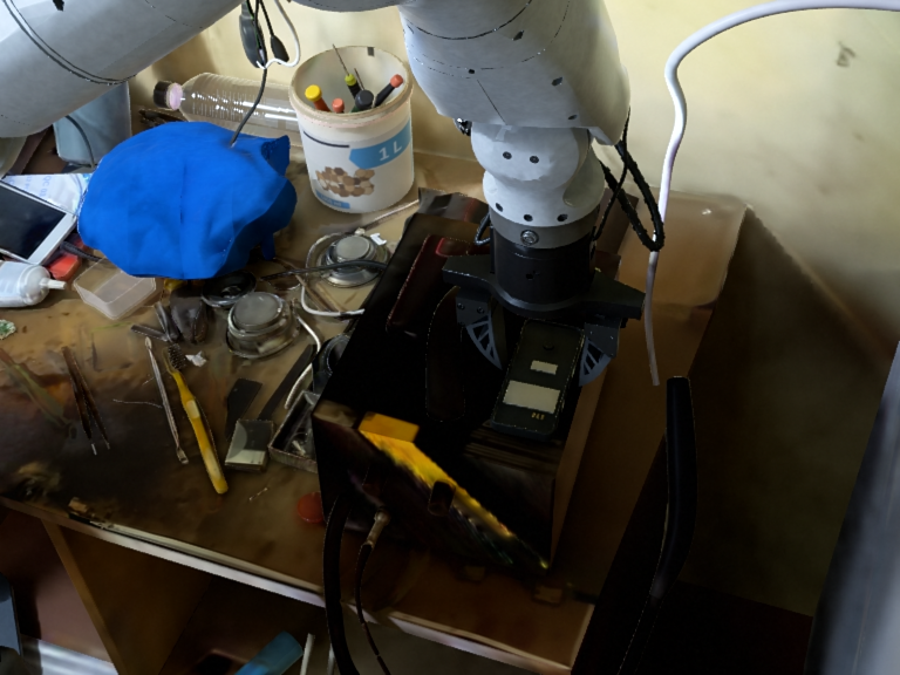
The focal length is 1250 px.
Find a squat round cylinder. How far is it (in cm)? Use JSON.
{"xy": [257, 339], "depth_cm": 119.7}
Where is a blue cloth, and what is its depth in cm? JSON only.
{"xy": [205, 231], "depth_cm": 121.5}
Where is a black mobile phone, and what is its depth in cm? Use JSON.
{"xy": [537, 384], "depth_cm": 97.5}
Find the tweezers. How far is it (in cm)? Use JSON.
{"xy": [73, 372], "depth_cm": 120.2}
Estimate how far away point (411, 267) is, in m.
1.066
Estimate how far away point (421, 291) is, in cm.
104.6
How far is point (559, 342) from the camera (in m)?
1.005
